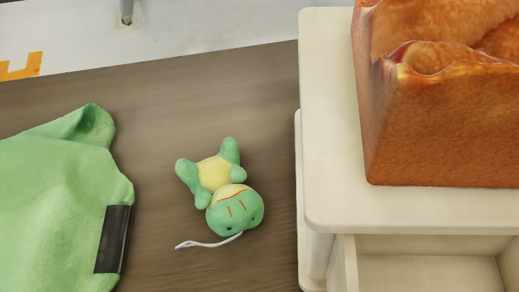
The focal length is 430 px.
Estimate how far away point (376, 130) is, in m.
0.174
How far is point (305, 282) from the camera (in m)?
0.274
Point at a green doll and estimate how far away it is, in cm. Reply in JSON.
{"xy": [236, 203], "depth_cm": 28.5}
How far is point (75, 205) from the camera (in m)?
0.305
